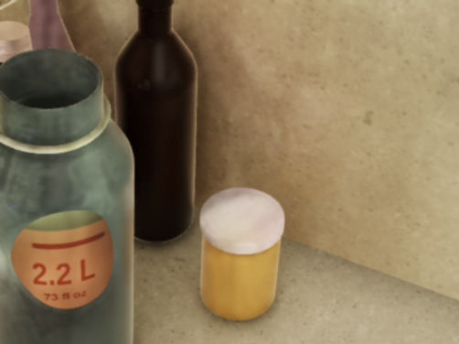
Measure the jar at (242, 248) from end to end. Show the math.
Physical span ≈ 11.4 cm
Opposite edges: (242, 187), (242, 319)
Apparent span = 319 - 187 = 132 px
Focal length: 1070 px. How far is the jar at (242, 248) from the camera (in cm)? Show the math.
Depth = focal length * physical span / apparent span = 1070 * 11.4 / 132 = 92.4 cm
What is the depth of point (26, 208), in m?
0.705
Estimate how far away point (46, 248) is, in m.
0.726
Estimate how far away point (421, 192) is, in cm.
90.2
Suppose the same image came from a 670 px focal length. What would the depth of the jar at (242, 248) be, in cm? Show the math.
Depth = focal length * physical span / apparent span = 670 * 11.4 / 132 = 57.9 cm
